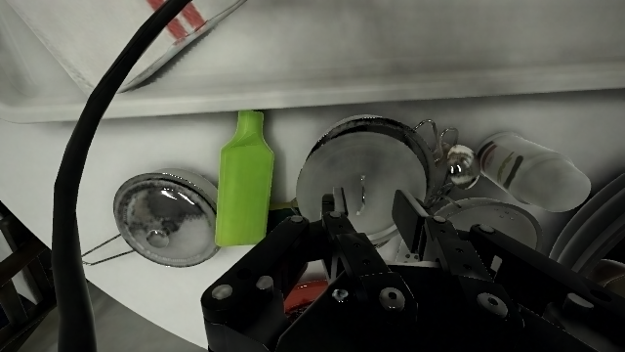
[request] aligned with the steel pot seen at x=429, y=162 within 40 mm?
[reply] nope
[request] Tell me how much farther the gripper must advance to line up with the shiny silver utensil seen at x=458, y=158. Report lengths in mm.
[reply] approximately 44 mm
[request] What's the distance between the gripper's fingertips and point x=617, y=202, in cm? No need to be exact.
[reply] approximately 20 cm
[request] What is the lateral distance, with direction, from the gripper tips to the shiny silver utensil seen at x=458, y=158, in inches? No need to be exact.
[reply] 3 in to the right
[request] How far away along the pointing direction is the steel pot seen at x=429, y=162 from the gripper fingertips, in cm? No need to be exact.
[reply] approximately 3 cm
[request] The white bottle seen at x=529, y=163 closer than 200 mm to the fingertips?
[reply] yep
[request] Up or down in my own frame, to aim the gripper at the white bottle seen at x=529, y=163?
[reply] up
